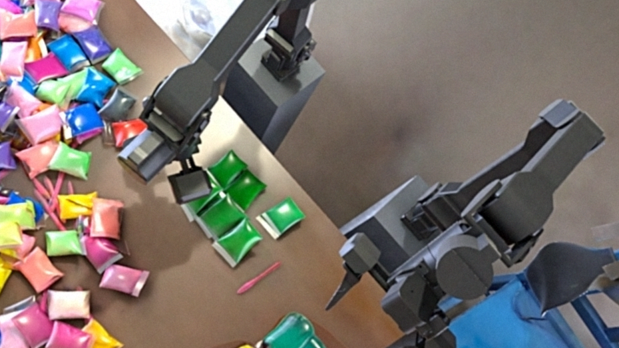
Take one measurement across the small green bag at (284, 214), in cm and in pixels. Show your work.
Real span ≈ 6.2 cm
Edges: (270, 225), (296, 206)
Apparent span = √((296 - 270)² + (225 - 206)²) = 32 px
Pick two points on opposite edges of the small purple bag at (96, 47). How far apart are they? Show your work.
Real span ≈ 6.9 cm
Edges: (84, 29), (104, 59)
Apparent span = √((104 - 84)² + (59 - 29)²) = 36 px
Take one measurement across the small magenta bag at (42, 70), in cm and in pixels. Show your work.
Real span ≈ 6.4 cm
Edges: (30, 75), (61, 63)
Apparent span = √((61 - 30)² + (75 - 63)²) = 33 px
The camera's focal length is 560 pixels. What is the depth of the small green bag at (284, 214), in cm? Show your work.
Depth = focal length × real span / apparent span = 560 × 6.2 / 32 = 108.5 cm
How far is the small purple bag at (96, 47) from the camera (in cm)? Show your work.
Depth = focal length × real span / apparent span = 560 × 6.9 / 36 = 107.3 cm
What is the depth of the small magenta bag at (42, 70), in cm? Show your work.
Depth = focal length × real span / apparent span = 560 × 6.4 / 33 = 108.6 cm
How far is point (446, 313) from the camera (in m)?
1.762
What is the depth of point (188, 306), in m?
0.985
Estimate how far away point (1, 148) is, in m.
0.968
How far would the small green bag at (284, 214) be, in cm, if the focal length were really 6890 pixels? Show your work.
Depth = focal length × real span / apparent span = 6890 × 6.2 / 32 = 1334.9 cm
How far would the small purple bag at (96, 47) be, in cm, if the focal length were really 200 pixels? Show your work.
Depth = focal length × real span / apparent span = 200 × 6.9 / 36 = 38.3 cm
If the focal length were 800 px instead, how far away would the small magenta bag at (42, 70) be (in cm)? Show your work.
Depth = focal length × real span / apparent span = 800 × 6.4 / 33 = 155.2 cm
